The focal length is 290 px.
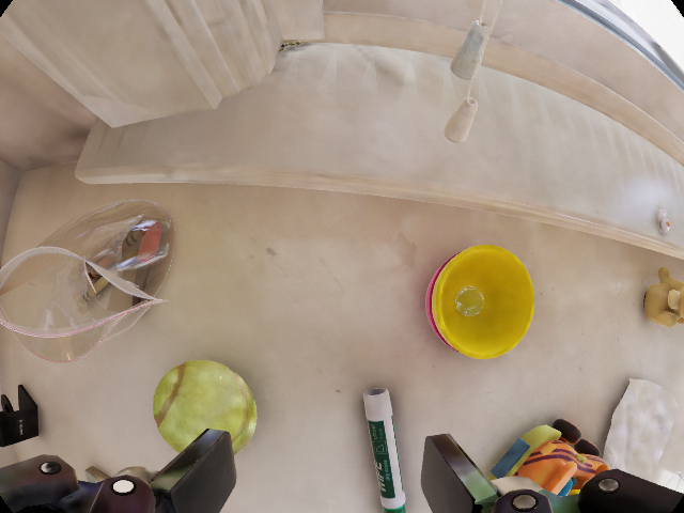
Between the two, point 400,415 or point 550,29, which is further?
point 400,415

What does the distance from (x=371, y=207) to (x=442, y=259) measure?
5.9 centimetres

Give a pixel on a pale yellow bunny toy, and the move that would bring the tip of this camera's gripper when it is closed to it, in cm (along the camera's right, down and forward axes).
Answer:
[656,308], offset (29.6, -1.7, 6.9)

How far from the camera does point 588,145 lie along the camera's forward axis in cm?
11.7

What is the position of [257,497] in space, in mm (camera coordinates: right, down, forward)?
(-64, 182, 157)

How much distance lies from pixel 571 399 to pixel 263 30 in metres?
0.321

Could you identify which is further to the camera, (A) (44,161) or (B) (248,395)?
(A) (44,161)

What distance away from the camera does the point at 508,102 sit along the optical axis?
0.122 m

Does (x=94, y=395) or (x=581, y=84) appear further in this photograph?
(x=94, y=395)

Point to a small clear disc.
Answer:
[469, 302]

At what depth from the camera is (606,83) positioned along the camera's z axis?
0.101 m

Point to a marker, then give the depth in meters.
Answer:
(372, 398), 0.154 meters

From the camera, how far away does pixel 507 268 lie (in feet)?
0.479

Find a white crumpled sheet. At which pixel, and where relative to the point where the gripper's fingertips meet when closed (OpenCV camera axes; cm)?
(626,413), offset (28.0, 8.6, 7.0)

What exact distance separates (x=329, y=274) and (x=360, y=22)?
0.150m

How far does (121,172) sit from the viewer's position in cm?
12.4

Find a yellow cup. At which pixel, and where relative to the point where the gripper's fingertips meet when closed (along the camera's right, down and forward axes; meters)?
(504, 277), offset (0.101, -0.053, 0.073)

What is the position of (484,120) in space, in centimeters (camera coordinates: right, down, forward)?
(7.1, -6.8, 12.0)

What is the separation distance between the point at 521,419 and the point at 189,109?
29.4 cm

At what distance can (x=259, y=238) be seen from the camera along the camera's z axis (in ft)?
0.615

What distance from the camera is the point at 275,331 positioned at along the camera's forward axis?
178mm

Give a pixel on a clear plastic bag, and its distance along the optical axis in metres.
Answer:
[124, 246], 0.153 metres

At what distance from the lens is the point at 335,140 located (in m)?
0.119
